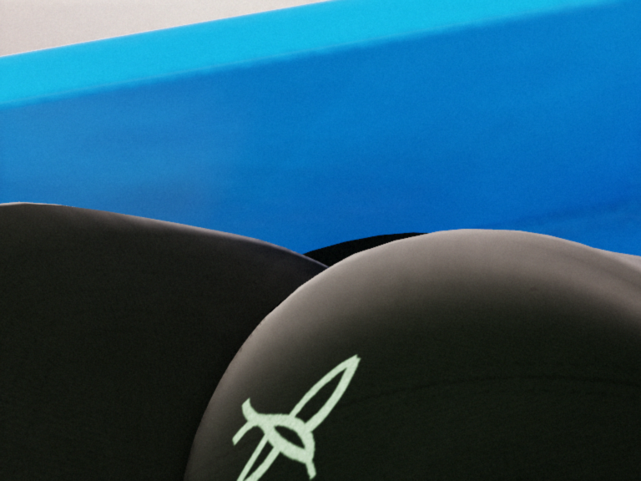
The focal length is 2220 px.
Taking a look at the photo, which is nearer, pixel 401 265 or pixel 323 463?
pixel 323 463

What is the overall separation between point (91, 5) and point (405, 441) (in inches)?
11.36

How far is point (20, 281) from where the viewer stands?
1.788 ft

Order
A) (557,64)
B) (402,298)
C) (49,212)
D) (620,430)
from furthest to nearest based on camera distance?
(557,64)
(49,212)
(402,298)
(620,430)

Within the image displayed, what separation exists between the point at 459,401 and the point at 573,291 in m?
0.046

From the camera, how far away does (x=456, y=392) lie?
1.577 ft

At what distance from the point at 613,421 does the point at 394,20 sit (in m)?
0.150

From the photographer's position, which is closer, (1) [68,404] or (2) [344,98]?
(1) [68,404]

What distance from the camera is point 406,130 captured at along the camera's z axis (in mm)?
627

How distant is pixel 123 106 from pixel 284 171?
67mm

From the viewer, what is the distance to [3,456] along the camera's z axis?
0.511 meters

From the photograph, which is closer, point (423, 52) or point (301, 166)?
point (423, 52)

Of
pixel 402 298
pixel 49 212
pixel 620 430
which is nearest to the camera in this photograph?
pixel 620 430

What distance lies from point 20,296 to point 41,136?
0.065 metres

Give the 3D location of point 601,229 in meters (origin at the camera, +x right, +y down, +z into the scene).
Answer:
(0.088, -0.004, 0.698)

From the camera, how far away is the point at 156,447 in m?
0.527

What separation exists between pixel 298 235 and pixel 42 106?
12.1 centimetres

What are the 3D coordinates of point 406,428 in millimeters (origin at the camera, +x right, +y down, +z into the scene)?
(19, 41, 480)

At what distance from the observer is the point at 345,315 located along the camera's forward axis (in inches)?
20.49

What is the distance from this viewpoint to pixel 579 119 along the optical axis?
25.25 inches

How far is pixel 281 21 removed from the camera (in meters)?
0.582

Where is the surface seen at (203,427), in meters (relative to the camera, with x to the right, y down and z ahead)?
(-0.028, 0.045, 0.533)

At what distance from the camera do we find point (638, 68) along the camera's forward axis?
0.621 meters
